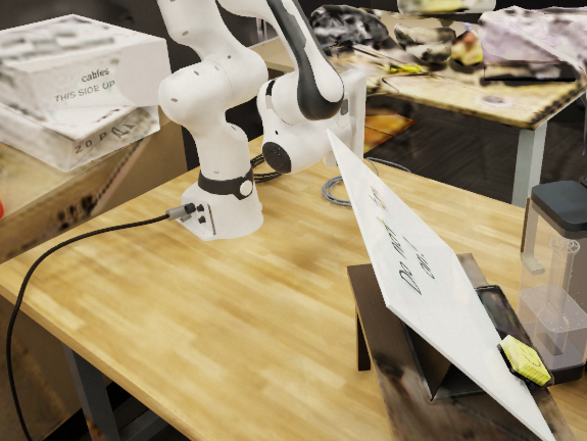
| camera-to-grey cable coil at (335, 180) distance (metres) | 1.72 |
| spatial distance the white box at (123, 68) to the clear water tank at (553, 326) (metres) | 1.26 |
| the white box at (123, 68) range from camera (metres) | 1.79 |
